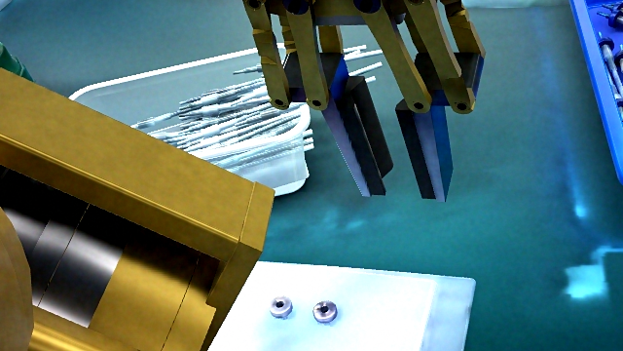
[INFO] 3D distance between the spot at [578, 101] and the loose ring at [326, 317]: 266 millimeters.
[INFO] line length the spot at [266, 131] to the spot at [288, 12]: 298 millimeters.
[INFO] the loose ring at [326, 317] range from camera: 490 millimeters.
